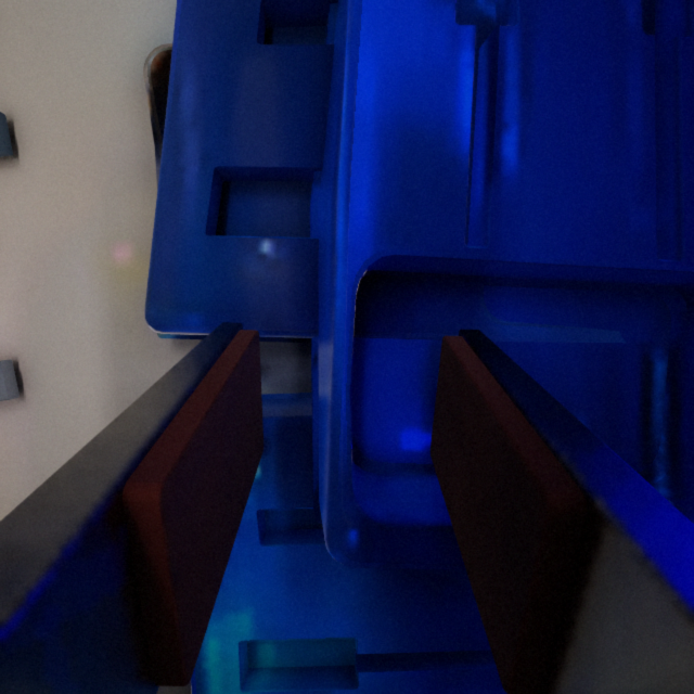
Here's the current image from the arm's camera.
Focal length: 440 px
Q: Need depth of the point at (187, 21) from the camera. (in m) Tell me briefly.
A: The depth of the point at (187, 21) is 0.094 metres.
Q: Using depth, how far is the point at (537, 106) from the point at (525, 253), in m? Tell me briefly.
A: Measured point to point, the point at (537, 106) and the point at (525, 253) are 0.026 metres apart.
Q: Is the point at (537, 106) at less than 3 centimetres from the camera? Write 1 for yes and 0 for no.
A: 0
